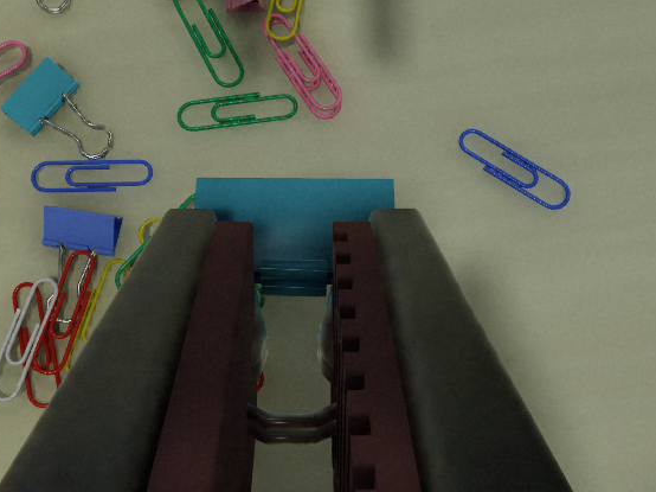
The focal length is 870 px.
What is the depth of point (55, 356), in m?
0.23
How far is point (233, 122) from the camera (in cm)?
23.9
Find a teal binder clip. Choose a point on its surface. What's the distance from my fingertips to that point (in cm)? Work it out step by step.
Where the fingertips would meet: at (293, 335), depth ≈ 7.2 cm
Teal binder clip: at (50, 90), depth ≈ 24.1 cm
Forward = object depth - fingertip depth = 24.1 - 7.2 = 16.9 cm
Right of the fingertips ≈ -7.0 cm
Down from the fingertips ≈ -4.3 cm
Straight-line distance = sqrt(forward^2 + right^2 + down^2) = sqrt(16.9^2 + (-7.0)^2 + (-4.3)^2) = 18.8 cm
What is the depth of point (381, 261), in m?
0.06
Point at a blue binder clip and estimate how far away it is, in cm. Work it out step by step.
Pixel: (84, 232)
Opposite edges: (41, 242), (114, 254)
Span in the image = sqrt((114 - 41)^2 + (254 - 242)^2) = 74 px
Physical span ≈ 2.0 cm
Distance from the camera = focal length * physical span / span in the image = 870 * 2.0 / 74 = 23.5 cm
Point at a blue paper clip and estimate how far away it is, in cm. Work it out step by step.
Pixel: (76, 187)
Opposite edges: (31, 177), (152, 175)
Span in the image = sqrt((152 - 31)^2 + (177 - 175)^2) = 121 px
Physical span ≈ 3.4 cm
Distance from the camera = focal length * physical span / span in the image = 870 * 3.4 / 121 = 24.4 cm
